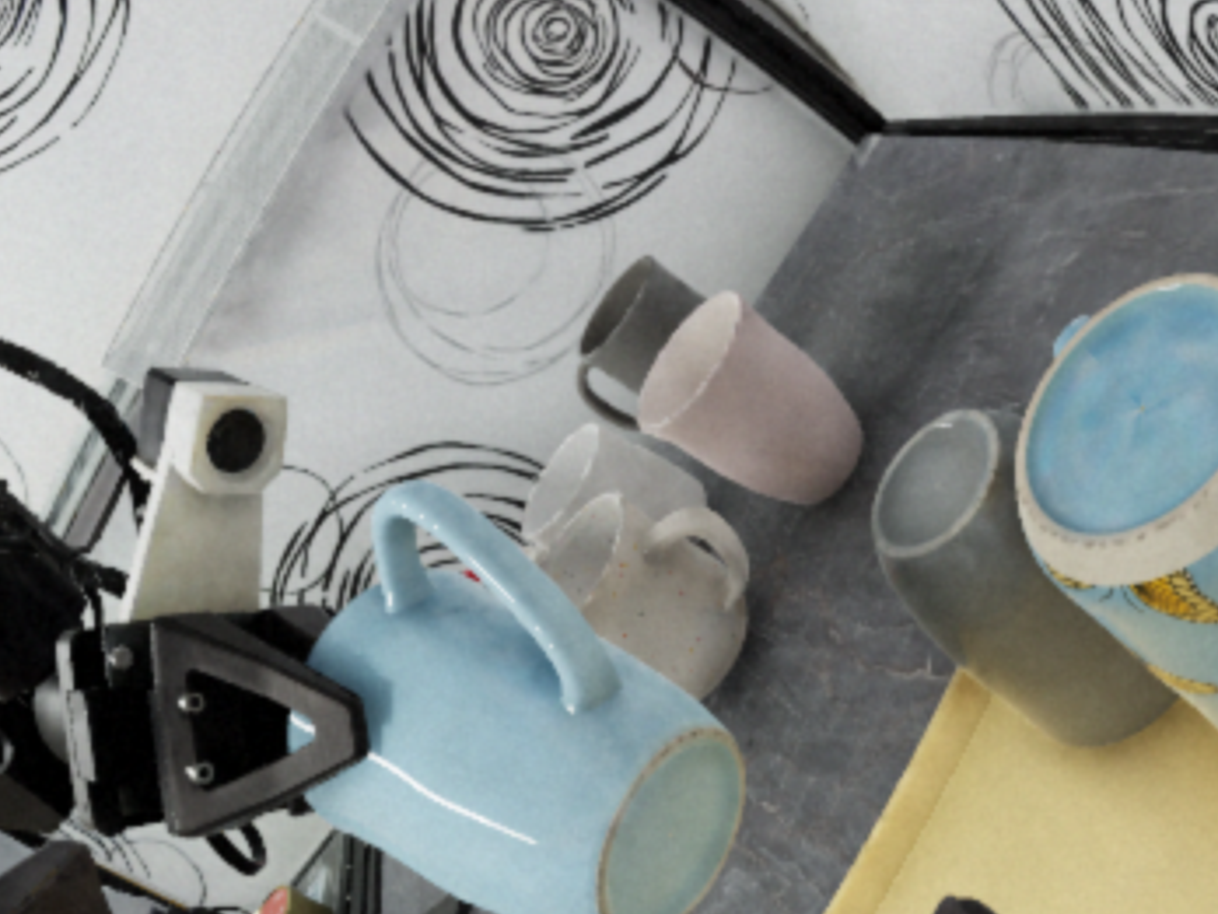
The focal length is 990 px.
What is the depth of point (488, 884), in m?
0.220
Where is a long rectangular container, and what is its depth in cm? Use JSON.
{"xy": [211, 264], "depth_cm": 66.7}
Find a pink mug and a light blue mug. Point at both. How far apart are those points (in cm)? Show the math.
Pink mug: pixel (743, 390), depth ≈ 46.1 cm
Light blue mug: pixel (596, 758), depth ≈ 20.9 cm
Offset across the image ≈ 14.4 cm
Depth offset = 46.1 - 20.9 = 25.2 cm
Total distance = √(offset across the image² + depth offset²) = √(14.4² + 25.2²) = 29.0 cm
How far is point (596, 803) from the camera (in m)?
0.204
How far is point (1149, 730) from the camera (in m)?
0.253
